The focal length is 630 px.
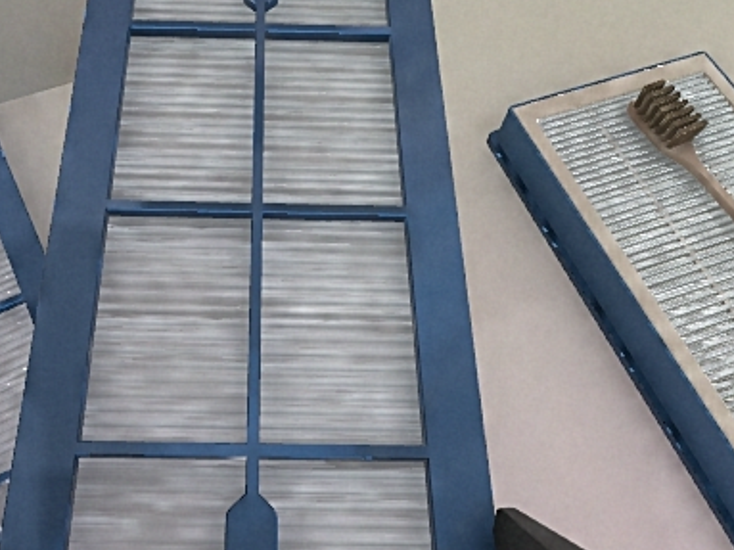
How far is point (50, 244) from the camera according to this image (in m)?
0.123

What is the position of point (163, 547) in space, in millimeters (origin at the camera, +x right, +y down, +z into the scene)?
(-37, 48, 104)

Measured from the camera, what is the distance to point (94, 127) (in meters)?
0.138

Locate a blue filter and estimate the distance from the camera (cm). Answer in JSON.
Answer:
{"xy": [276, 512], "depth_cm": 11.1}

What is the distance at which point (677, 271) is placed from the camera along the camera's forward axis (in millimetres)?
218

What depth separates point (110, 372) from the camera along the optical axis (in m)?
0.116

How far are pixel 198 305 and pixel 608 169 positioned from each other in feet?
0.532

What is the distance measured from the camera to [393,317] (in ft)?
0.436

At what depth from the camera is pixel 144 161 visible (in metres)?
0.140

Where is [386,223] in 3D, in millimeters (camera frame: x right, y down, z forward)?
(2, -11, 143)

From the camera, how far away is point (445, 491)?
0.114m

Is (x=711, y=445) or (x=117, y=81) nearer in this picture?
(x=117, y=81)

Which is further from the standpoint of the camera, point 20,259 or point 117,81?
point 20,259

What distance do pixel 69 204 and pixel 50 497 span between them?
2.40 inches

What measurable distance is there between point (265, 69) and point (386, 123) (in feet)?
0.107

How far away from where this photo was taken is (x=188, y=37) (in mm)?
158

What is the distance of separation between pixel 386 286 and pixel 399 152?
3.3cm
